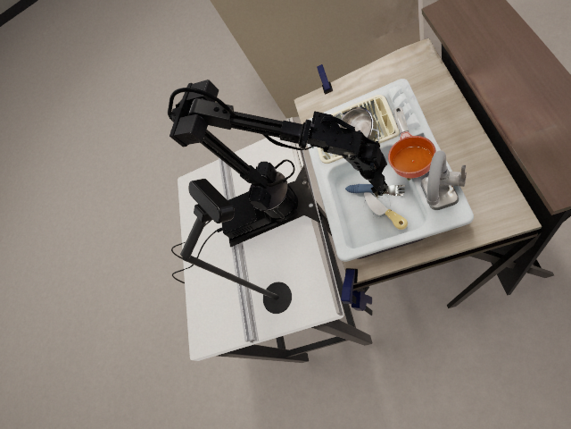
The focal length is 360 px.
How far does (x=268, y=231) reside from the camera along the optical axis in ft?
2.941

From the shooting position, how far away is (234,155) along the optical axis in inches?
27.98

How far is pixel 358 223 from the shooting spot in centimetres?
80.9

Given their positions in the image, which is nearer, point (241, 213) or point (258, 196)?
point (258, 196)

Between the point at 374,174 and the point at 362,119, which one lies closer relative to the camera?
the point at 374,174

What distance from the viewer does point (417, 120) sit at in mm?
782

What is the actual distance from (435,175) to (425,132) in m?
0.234

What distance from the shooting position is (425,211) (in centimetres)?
70.9

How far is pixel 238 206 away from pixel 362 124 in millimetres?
361

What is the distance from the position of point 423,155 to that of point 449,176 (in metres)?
0.096

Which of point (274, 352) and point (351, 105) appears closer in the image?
point (351, 105)

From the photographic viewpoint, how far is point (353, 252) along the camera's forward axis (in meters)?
0.728

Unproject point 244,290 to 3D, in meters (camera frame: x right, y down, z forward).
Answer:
(-0.098, 0.182, 0.858)

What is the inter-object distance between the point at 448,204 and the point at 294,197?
1.154 ft

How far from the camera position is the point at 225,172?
1.030 meters

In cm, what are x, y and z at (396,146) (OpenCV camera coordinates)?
(23.6, -14.5, 75.6)

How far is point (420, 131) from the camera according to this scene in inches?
30.39
